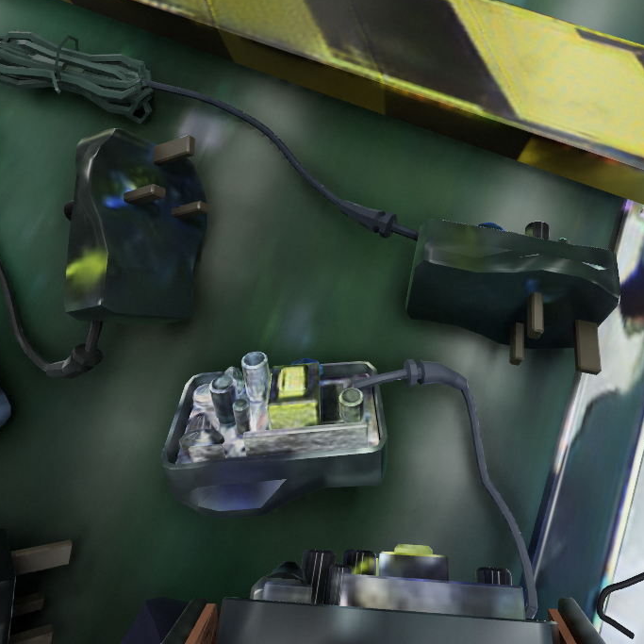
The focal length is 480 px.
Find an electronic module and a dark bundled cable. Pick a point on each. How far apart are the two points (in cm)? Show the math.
Electronic module: at (300, 447), depth ≈ 15.7 cm
Dark bundled cable: at (113, 89), depth ≈ 22.3 cm
Offset in the image plane ≈ 17.2 cm
Depth offset = 22.3 - 15.7 = 6.6 cm
Total distance = sqrt(offset in the image plane^2 + depth offset^2) = sqrt(17.2^2 + 6.6^2) = 18.4 cm
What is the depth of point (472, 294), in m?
0.176
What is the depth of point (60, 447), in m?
0.203
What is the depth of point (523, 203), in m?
0.221
